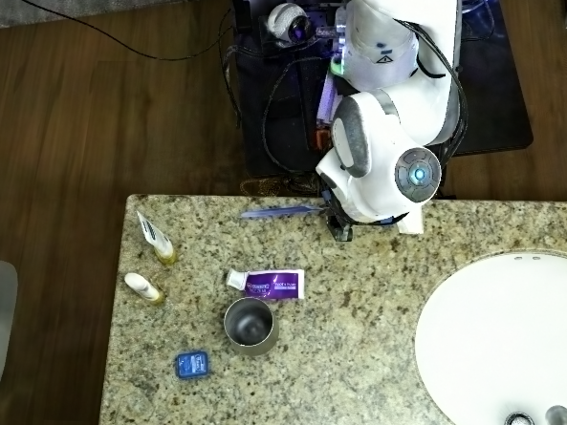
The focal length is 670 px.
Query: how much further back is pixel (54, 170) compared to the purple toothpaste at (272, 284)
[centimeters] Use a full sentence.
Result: Along the optical axis, pixel (54, 170) is offset behind the purple toothpaste at (272, 284) by 104.9 cm.
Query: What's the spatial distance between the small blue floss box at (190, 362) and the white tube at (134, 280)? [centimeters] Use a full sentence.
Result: In the real scene, the small blue floss box at (190, 362) and the white tube at (134, 280) are separated by 17.3 cm, point to point.
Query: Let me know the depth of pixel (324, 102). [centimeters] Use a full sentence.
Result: Pixel (324, 102) appears at a camera distance of 135.6 cm.
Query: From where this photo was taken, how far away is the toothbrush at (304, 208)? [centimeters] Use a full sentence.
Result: In camera coordinates, the toothbrush at (304, 208) has a depth of 118.8 cm.
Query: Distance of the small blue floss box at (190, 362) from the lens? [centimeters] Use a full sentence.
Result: Looking through the camera, the small blue floss box at (190, 362) is about 112.4 cm away.
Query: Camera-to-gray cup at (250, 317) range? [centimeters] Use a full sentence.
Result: The range from the camera to the gray cup at (250, 317) is 115.5 cm.
